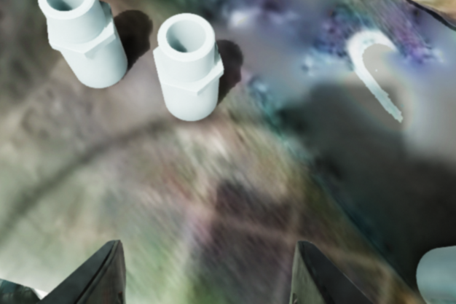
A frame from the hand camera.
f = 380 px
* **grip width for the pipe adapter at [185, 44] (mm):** 32
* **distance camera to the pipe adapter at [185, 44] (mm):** 189
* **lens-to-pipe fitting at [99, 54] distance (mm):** 194
